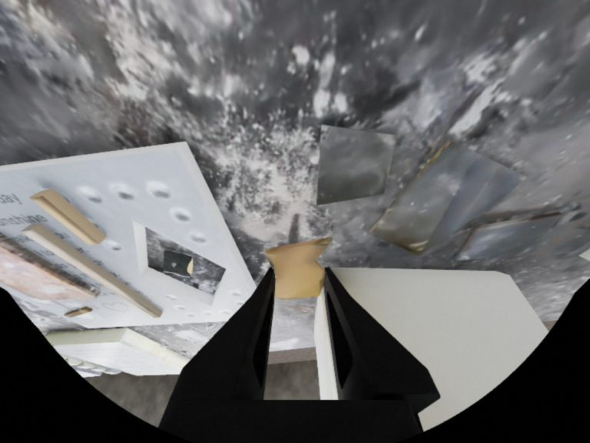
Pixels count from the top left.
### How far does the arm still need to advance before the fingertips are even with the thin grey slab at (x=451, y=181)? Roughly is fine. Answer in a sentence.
The approach depth from the fingertips to the thin grey slab at (x=451, y=181) is about 3 cm.

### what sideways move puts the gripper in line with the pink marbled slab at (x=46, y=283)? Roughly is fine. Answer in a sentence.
The lateral shift required before the jaws line up with the pink marbled slab at (x=46, y=283) is 25 cm left.

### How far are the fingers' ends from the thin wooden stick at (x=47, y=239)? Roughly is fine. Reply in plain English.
Distance from the fingertips to the thin wooden stick at (x=47, y=239): 20 cm.

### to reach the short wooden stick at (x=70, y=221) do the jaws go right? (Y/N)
N

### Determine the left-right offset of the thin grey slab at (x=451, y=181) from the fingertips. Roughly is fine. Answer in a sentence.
I need to move sideways to line up with the thin grey slab at (x=451, y=181), and the move is 11 cm right.

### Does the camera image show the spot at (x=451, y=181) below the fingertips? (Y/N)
N.

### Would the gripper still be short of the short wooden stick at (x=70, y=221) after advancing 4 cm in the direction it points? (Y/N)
N

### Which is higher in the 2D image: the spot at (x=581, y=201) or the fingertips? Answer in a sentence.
In the 2D image, the spot at (x=581, y=201) appears higher than the fingertips.

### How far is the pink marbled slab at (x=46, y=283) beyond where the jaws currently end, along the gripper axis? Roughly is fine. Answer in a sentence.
The gripper's remaining advance to be level with the pink marbled slab at (x=46, y=283) is 3 cm.

